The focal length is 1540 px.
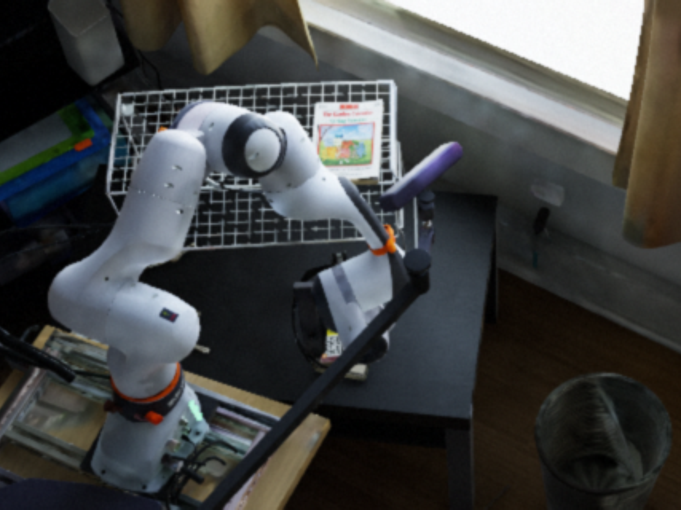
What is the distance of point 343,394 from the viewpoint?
3084 millimetres

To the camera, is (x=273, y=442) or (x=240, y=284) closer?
(x=273, y=442)

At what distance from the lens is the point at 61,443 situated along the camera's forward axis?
272.4 cm

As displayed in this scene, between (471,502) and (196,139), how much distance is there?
4.176ft

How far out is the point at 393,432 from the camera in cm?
328.4

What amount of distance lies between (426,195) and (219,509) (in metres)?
0.582

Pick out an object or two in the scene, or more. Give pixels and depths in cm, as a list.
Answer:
- waste basket [582,437]: 337.8 cm
- white wire shelf [120,112]: 310.0 cm

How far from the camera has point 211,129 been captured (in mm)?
2440

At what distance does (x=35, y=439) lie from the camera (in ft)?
9.013

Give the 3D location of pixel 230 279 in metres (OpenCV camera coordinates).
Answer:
(-0.233, 0.052, 3.262)

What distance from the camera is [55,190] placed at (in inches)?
140.16

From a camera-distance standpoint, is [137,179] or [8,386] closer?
[137,179]

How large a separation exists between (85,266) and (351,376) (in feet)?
2.697

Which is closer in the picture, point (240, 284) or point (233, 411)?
point (233, 411)

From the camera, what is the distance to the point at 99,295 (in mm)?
2406

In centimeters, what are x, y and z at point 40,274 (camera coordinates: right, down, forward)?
(-72.7, 4.8, 375.1)

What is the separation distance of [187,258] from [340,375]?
3.337 feet

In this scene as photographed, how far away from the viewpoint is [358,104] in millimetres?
2999
